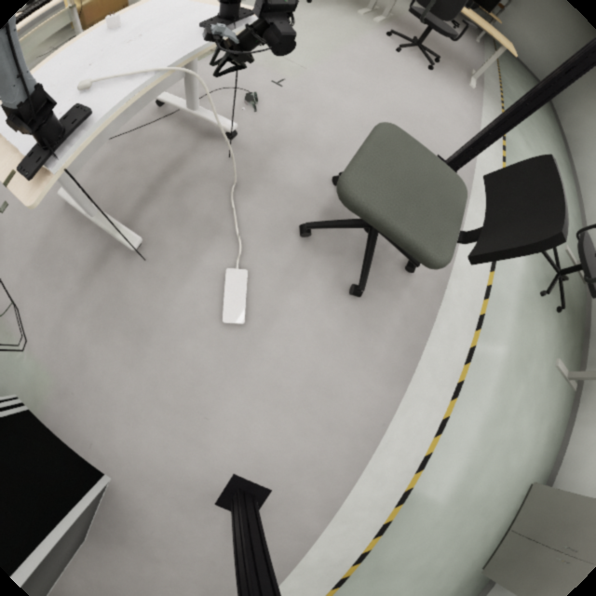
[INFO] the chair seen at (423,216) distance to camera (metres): 0.80
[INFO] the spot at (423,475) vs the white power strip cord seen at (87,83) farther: spot at (423,475)
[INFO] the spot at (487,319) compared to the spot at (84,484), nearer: spot at (84,484)
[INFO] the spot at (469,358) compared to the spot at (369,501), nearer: spot at (369,501)
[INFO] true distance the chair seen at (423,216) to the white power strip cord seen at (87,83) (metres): 1.03
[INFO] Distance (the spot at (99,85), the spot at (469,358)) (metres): 1.91
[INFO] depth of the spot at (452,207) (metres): 0.84
